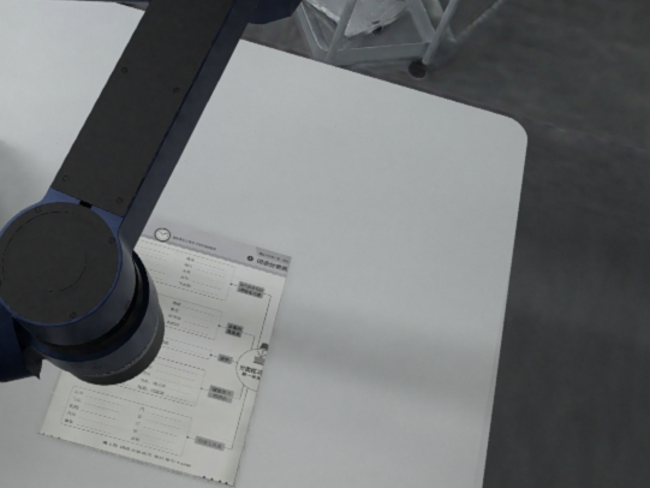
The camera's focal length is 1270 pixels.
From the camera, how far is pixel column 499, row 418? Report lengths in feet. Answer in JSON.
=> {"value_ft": 7.7}
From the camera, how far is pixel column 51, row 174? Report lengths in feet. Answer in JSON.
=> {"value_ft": 4.9}
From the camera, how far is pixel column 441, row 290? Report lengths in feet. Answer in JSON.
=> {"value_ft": 4.9}
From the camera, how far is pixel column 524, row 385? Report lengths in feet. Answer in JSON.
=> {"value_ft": 7.8}
